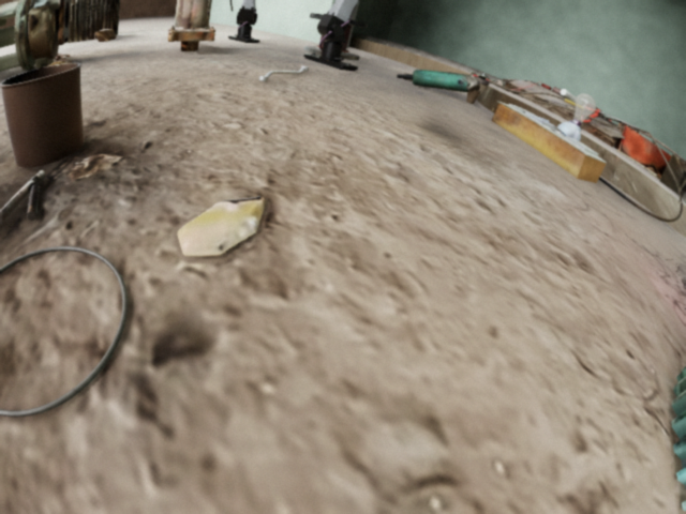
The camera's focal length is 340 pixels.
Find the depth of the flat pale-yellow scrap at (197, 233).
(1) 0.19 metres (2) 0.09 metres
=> 1
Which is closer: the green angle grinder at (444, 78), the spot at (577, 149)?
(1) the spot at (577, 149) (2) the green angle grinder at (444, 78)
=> 1
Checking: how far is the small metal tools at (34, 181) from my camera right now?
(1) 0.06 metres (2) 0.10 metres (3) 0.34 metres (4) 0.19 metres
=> 4
